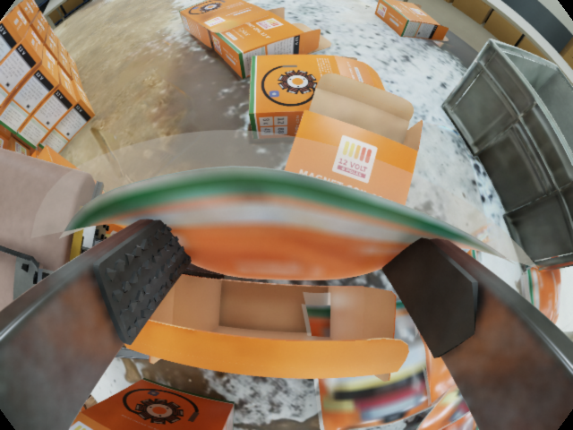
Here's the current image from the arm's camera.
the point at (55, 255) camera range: 0.08m
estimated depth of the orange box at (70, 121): 0.25m
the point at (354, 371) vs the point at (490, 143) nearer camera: the point at (354, 371)
